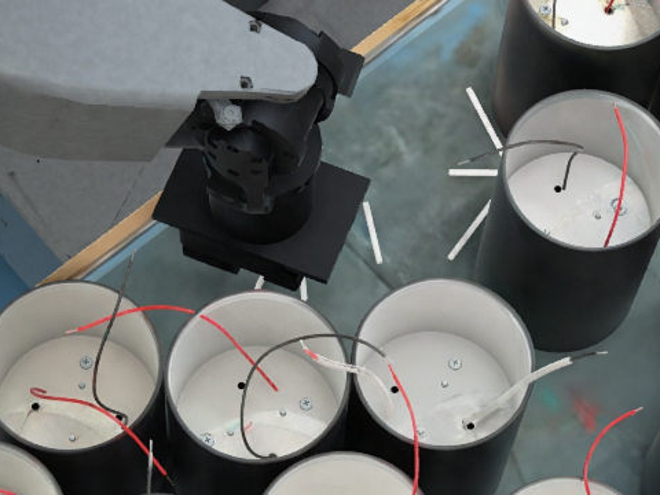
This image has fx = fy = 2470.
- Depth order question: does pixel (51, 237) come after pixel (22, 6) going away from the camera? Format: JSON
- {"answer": true}
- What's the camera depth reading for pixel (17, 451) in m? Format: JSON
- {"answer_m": 1.25}
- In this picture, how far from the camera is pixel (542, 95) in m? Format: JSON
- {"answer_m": 1.41}
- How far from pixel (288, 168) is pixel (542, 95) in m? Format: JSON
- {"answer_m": 0.24}
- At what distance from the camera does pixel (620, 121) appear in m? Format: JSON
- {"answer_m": 1.32}
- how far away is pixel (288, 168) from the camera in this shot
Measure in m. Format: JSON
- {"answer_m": 1.23}
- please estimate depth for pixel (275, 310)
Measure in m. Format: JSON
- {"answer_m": 1.30}
